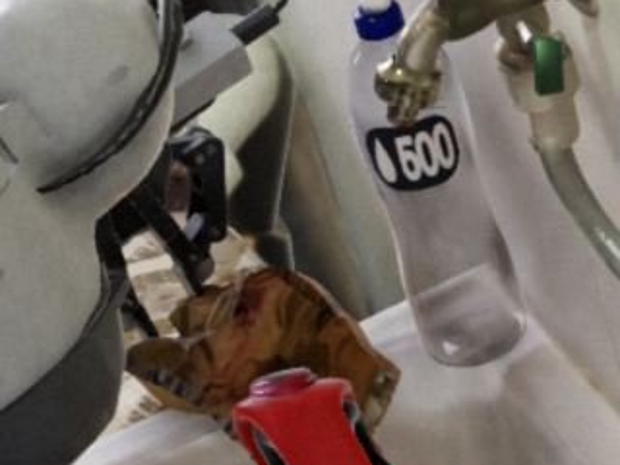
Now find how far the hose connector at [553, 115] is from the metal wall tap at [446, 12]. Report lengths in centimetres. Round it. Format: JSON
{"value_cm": 7}
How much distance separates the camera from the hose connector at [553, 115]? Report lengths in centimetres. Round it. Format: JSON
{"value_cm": 151}
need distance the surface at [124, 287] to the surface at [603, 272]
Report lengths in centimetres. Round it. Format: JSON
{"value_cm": 36}
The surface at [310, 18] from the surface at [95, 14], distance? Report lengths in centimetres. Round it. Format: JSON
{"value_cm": 70}
